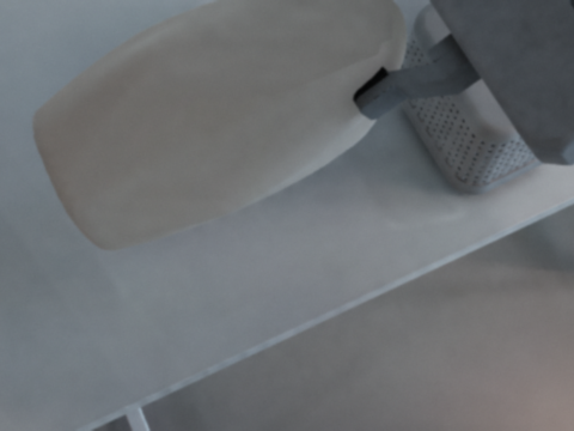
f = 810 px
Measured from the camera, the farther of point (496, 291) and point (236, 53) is point (496, 291).
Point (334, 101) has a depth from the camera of 321 mm.
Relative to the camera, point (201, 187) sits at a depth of 335 mm.
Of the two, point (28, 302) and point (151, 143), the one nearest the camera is point (151, 143).
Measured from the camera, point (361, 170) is 465 mm away.
